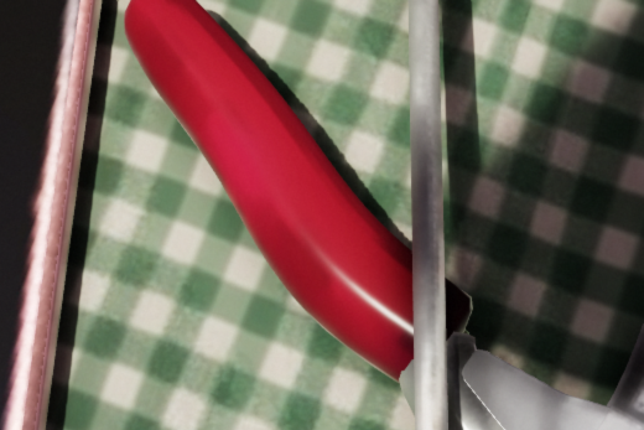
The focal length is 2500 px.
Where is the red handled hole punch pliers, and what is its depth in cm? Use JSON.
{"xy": [302, 207], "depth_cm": 49.4}
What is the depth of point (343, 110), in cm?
52.6
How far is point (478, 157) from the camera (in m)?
0.52
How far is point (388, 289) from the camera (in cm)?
48.6
